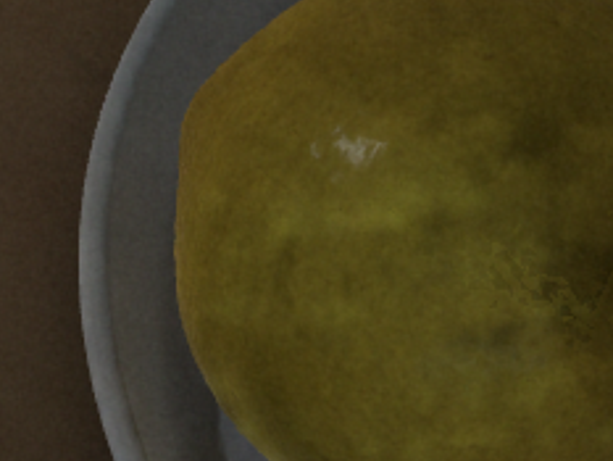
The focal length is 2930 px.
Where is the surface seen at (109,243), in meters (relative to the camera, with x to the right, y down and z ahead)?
(-0.024, 0.002, 0.360)

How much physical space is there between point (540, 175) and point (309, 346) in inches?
1.20

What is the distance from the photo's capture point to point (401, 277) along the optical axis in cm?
30.4

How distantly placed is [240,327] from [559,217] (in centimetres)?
3.7

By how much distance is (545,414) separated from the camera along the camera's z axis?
0.31 m

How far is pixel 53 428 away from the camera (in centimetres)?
36.7

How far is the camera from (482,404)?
30.6 centimetres

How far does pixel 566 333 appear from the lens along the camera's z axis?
30.4cm

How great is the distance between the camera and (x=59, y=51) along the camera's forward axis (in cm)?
41.9

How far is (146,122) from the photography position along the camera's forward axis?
1.251ft

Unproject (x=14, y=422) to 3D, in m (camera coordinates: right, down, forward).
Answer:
(-0.037, 0.024, 0.367)

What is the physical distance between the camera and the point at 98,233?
36.0 cm

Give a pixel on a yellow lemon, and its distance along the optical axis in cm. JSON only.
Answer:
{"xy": [498, 154], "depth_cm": 30.4}
